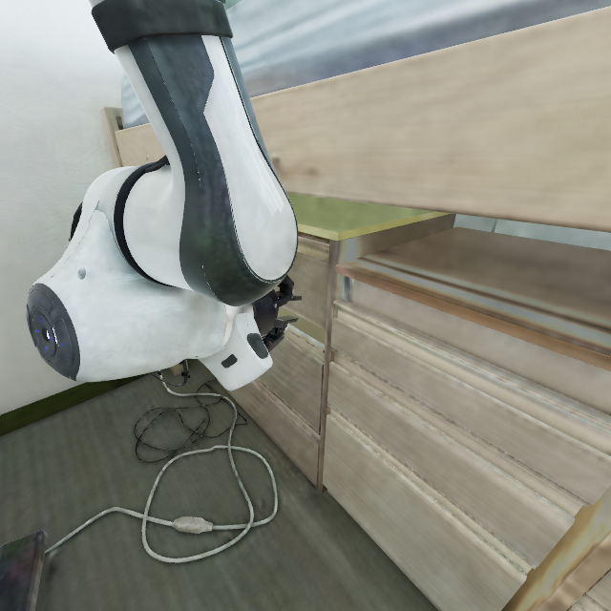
**Find the depth of the white power cable at (x=185, y=522). In cm, please. Use a full sentence.**
The white power cable at (x=185, y=522) lies at roughly 71.6 cm from the camera.

**Tell me the distance from the camera to the drawer at (x=268, y=416). In cm, please. Use a full sentence.**
The drawer at (x=268, y=416) appears at a camera distance of 92.3 cm.

**How much distance separates the camera from the surface at (x=36, y=461) (cm)? Use a full sentence.**
The surface at (x=36, y=461) appears at a camera distance of 87.1 cm.

